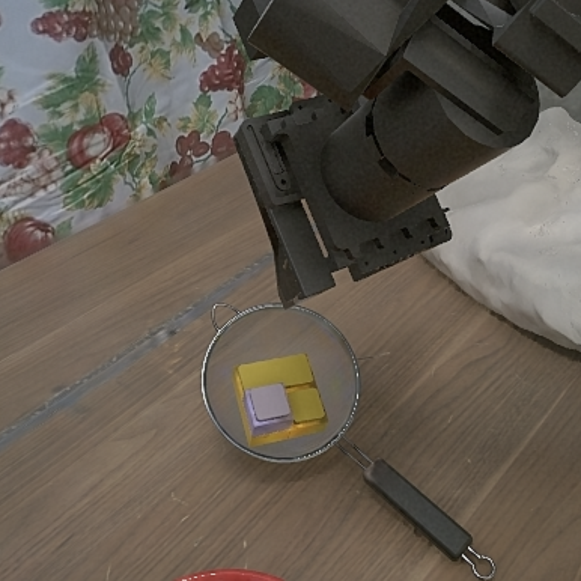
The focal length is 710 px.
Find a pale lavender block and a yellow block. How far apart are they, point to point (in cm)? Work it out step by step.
Pale lavender block: at (273, 399), depth ≈ 54.4 cm
Yellow block: at (262, 375), depth ≈ 57.8 cm
Gap across the image ≈ 1.6 cm
Depth gap = 57.8 - 54.4 = 3.4 cm
Distance = √(gap across the image² + depth gap²) = √(1.6² + 3.4²) = 3.8 cm
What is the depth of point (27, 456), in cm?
59.9
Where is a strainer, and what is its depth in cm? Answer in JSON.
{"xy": [232, 345], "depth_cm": 59.9}
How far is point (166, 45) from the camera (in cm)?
97.3
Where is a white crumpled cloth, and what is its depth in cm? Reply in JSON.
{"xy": [577, 196], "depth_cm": 72.9}
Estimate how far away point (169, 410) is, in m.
0.64
